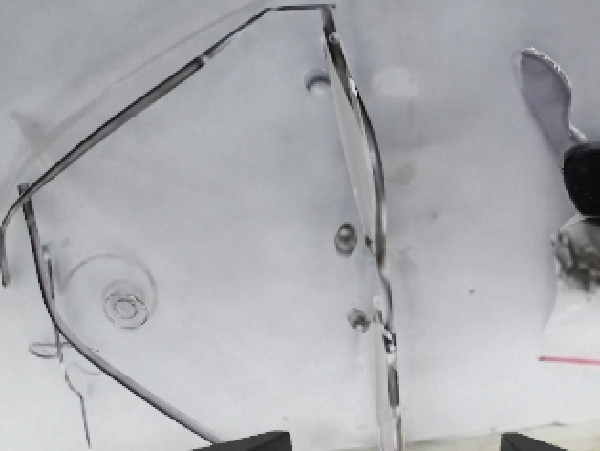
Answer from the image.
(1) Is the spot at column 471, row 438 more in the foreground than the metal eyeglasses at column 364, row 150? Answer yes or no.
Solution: No
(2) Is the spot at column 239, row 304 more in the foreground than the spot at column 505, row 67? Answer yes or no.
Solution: No
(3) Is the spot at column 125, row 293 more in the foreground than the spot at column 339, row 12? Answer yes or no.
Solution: No
